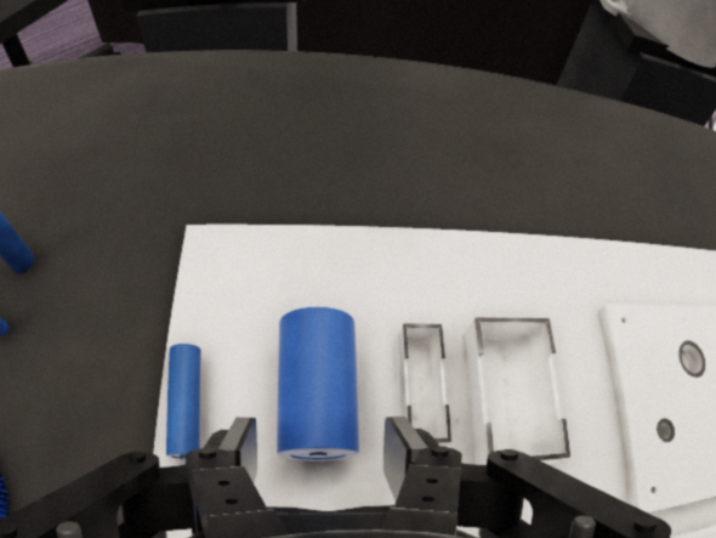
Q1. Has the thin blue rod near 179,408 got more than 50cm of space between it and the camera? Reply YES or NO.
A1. NO.

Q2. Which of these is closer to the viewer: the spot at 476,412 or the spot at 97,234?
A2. The spot at 476,412.

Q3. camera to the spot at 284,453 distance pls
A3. Approx. 17.8cm.

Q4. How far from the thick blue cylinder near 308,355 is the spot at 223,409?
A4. Approx. 5.2cm.

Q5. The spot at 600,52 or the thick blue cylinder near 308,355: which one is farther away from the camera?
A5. The spot at 600,52.

